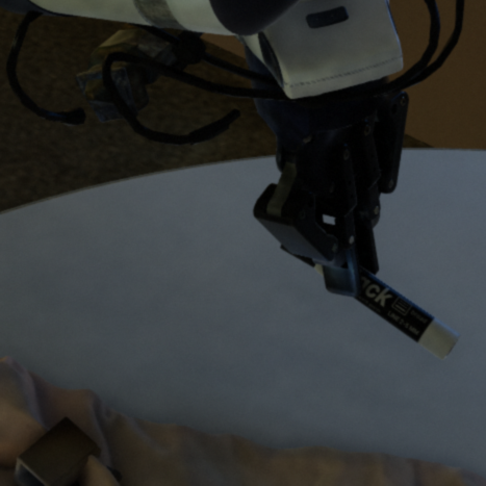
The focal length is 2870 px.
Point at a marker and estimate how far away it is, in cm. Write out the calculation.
Pixel: (430, 329)
Opposite edges: (363, 286), (452, 347)
Span in the image = sqrt((452 - 363)**2 + (347 - 286)**2) = 108 px
Physical span ~ 6.2 cm
Distance = focal length * physical span / span in the image = 2870 * 6.2 / 108 = 164.8 cm
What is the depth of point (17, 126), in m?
2.941
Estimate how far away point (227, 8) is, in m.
1.389
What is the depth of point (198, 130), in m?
1.483
